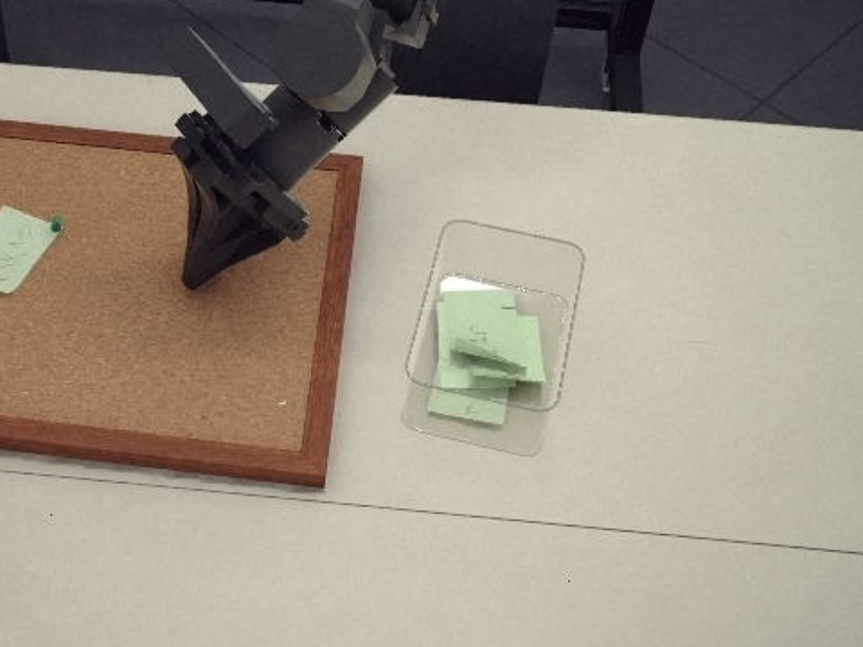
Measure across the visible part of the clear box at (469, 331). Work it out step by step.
Actual size ≈ 10.2 cm
Endpoints: (417, 320), (567, 353)
Apparent size = √((567 − 417)² + (353 − 320)²) = 154 px
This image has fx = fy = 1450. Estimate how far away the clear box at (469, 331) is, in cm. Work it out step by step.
Depth = focal length × actual size ÷ apparent size = 1450 × 10.2 ÷ 154 = 96.0 cm
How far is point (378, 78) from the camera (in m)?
0.950
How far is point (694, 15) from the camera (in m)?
2.471
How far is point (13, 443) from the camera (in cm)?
95.8
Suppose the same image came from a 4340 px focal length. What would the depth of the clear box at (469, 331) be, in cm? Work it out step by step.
Depth = focal length × actual size ÷ apparent size = 4340 × 10.2 ÷ 154 = 287.5 cm
